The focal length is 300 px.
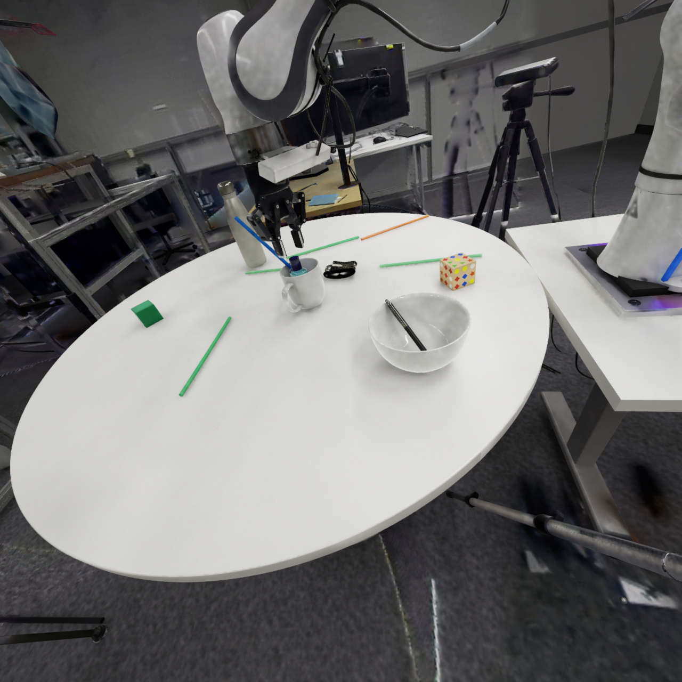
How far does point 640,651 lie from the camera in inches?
27.18

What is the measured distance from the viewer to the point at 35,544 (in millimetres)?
1201

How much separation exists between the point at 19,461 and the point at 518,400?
82.6 centimetres

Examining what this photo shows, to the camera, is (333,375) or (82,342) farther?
(82,342)

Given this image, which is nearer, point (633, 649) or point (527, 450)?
point (633, 649)

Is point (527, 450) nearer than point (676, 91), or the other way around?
point (676, 91)

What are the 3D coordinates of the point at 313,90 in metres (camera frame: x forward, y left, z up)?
(0.437, 0.040, 0.363)

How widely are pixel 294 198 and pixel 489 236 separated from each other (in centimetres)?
53.2

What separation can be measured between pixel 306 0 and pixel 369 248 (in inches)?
23.71

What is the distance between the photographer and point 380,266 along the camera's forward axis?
0.80 meters

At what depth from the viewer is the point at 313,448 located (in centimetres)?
42.7

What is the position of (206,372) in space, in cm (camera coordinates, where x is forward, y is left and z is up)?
(61.3, 27.3, -6.4)

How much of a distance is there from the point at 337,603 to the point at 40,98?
6.188ft

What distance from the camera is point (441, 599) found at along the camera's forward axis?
828mm

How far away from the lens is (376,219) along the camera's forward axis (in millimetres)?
1102

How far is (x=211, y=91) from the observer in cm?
46.6

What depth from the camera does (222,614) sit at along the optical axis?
0.91m

